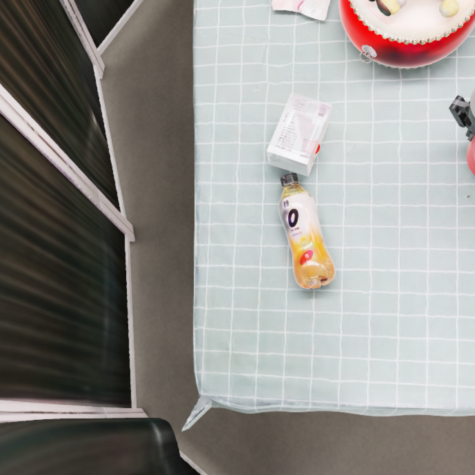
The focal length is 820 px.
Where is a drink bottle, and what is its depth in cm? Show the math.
Location: (291, 208)
Edges: (292, 182), (318, 287)
Apparent size = √((318 − 292)² + (287 − 182)²) = 108 px
Actual size ≈ 19.2 cm
Depth = focal length × actual size ÷ apparent size = 820 × 19.2 ÷ 108 = 145.8 cm
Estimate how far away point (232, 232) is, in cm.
150.6
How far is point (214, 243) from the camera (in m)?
1.510
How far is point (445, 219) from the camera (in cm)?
143.4
